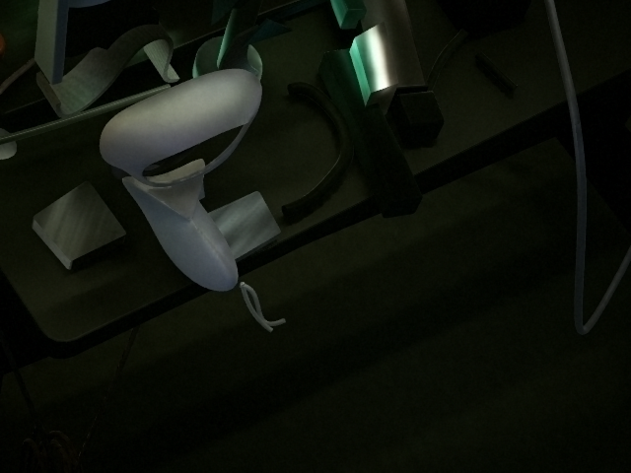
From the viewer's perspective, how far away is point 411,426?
6.539 ft

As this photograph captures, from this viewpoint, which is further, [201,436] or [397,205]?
[201,436]

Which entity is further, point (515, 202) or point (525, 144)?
point (515, 202)

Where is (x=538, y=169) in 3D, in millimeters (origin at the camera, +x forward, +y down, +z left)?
(2215, -79, -267)

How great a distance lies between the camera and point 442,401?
2.018 m

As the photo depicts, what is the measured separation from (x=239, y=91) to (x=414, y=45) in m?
0.239

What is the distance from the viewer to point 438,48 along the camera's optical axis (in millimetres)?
1224

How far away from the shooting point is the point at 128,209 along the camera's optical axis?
3.626ft

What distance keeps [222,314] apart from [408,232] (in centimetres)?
25.3

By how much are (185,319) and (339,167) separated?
0.884m

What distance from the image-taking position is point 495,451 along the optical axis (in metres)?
1.999

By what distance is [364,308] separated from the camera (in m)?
2.058

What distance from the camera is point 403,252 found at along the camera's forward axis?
2.109m

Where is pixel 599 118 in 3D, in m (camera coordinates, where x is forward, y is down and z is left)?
(2.073, -0.132, -0.318)

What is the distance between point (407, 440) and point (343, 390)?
0.287ft

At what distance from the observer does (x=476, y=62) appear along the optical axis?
1.225m

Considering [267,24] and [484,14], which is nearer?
[267,24]

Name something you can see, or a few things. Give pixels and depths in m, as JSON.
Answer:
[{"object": "hand controller", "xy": [163, 115], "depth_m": 0.971}]
